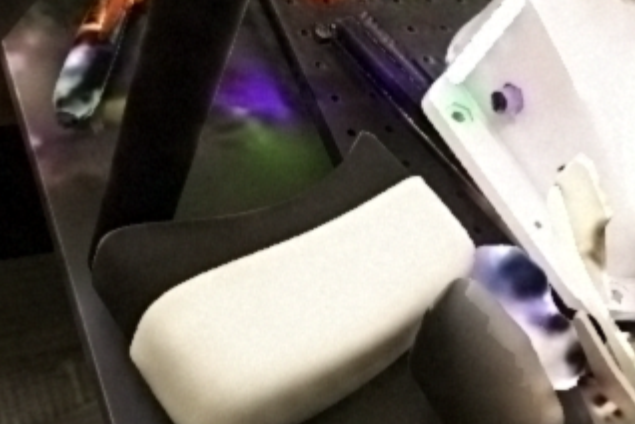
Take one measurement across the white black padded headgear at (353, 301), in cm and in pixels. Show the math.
Real size ≈ 23.2 cm
Edge pixels: (92, 273), (628, 332)
Size in the image = √((628 − 92)² + (332 − 273)²) = 539 px
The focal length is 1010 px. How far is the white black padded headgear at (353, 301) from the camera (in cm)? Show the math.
Depth = focal length × real size ÷ size in the image = 1010 × 23.2 ÷ 539 = 43.5 cm
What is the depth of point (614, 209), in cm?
51.6
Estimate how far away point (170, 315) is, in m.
0.399
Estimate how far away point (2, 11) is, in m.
0.187
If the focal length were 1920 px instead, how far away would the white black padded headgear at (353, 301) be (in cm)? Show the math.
Depth = focal length × real size ÷ size in the image = 1920 × 23.2 ÷ 539 = 82.6 cm
